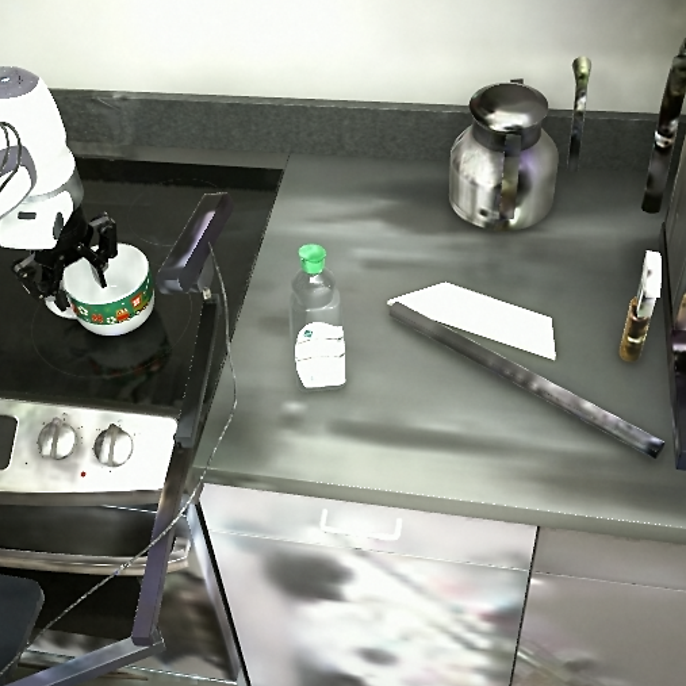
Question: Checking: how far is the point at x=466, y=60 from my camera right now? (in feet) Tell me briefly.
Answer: Approximately 5.0 feet.

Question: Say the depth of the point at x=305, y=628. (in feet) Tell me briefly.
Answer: 5.3 feet or so.

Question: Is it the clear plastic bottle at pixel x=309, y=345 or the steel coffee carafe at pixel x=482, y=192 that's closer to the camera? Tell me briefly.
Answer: That's the clear plastic bottle.

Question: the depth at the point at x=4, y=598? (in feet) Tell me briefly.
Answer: The camera is 3.9 feet from the point at x=4, y=598.

